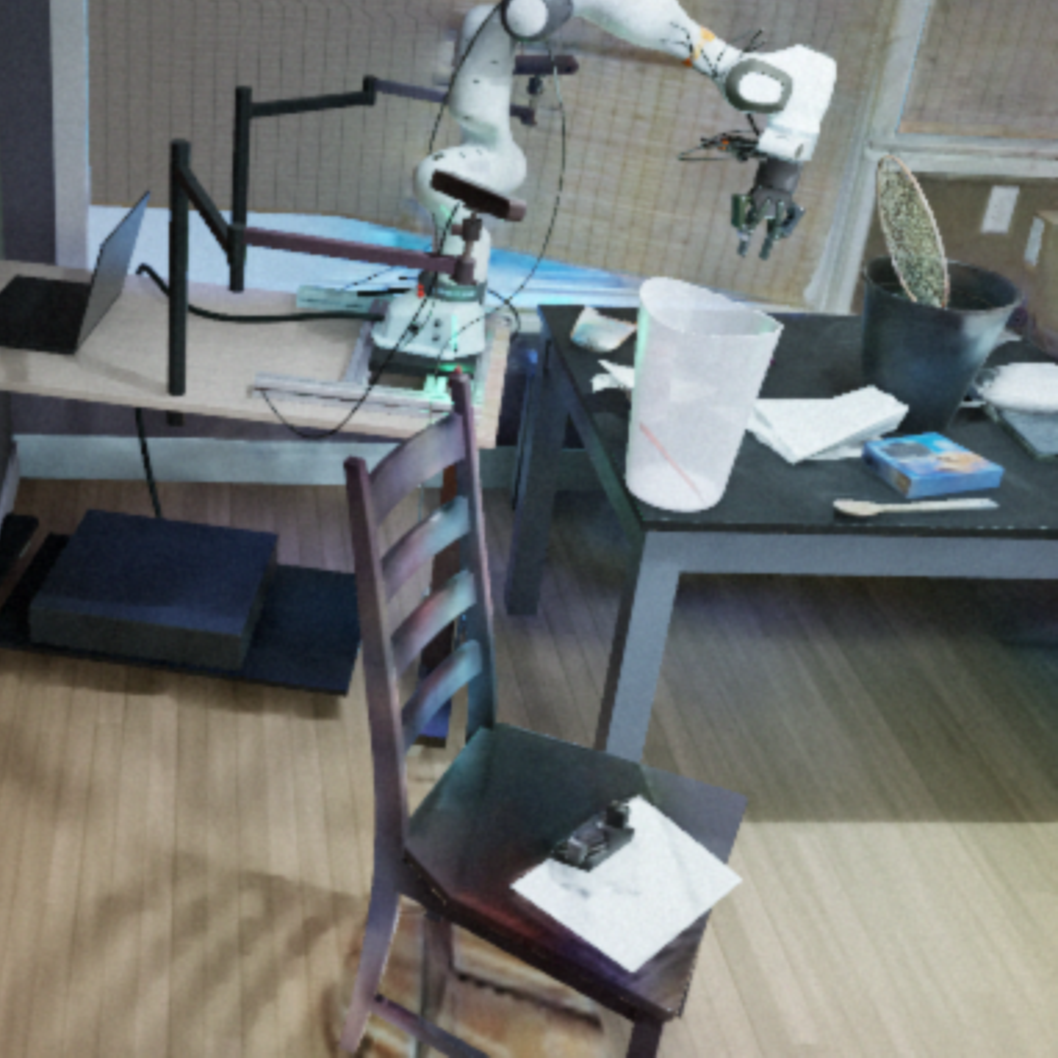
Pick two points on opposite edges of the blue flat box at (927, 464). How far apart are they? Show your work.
Physical span ≈ 19.7 cm
Edge pixels: (875, 471), (983, 457)
Span in the image = √((983 - 875)² + (471 - 457)²) = 109 px
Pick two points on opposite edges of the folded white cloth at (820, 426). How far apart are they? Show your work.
Physical span ≈ 26.7 cm
Edge pixels: (753, 433), (902, 418)
Span in the image = √((902 - 753)² + (433 - 418)²) = 150 px
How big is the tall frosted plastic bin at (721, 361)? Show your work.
Physical span ≈ 36.3 cm
Edge pixels: (642, 501), (716, 293)
Span in the image = √((716 - 642)² + (501 - 293)²) = 221 px
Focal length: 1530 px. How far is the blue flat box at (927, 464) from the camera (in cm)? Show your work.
Depth = focal length · physical span / span in the image = 1530 · 19.7 / 109 = 276.5 cm
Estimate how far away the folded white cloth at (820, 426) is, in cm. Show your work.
Depth = focal length · physical span / span in the image = 1530 · 26.7 / 150 = 272.3 cm
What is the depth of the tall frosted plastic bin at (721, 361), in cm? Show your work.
Depth = focal length · physical span / span in the image = 1530 · 36.3 / 221 = 251.3 cm
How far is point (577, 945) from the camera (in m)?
2.075
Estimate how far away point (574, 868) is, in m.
2.207
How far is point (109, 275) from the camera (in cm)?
299.0
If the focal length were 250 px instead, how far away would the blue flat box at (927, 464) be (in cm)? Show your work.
Depth = focal length · physical span / span in the image = 250 · 19.7 / 109 = 45.2 cm
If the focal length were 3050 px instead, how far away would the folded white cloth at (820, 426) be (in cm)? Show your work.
Depth = focal length · physical span / span in the image = 3050 · 26.7 / 150 = 542.9 cm
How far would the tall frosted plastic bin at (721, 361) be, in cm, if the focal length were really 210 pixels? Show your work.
Depth = focal length · physical span / span in the image = 210 · 36.3 / 221 = 34.5 cm
